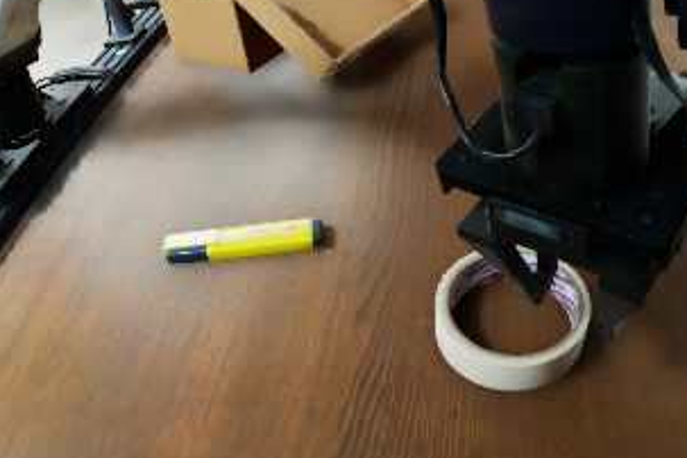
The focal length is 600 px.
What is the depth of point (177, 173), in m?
0.520
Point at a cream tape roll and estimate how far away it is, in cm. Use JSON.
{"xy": [545, 366], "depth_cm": 28.5}
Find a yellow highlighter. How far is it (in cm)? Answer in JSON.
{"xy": [259, 243], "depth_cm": 41.2}
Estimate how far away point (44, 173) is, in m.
0.555
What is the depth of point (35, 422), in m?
0.341
